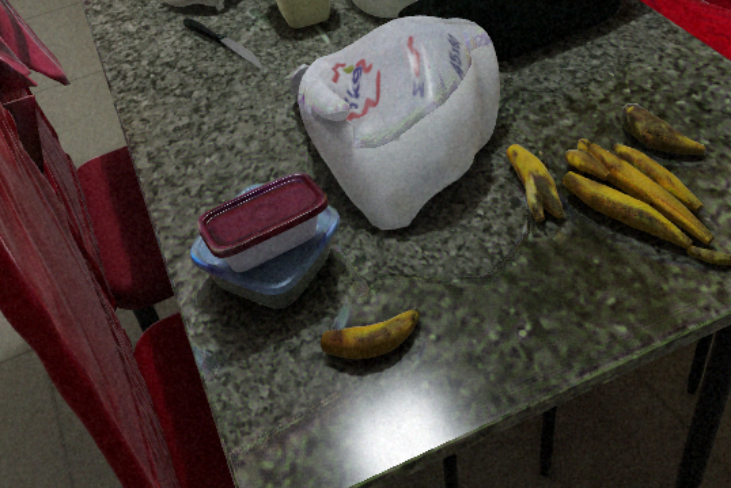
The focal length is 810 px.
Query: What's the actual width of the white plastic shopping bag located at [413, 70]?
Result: Around 22.6 centimeters across.
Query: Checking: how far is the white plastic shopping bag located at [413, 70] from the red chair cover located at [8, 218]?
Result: Roughly 42.4 centimeters in a straight line.
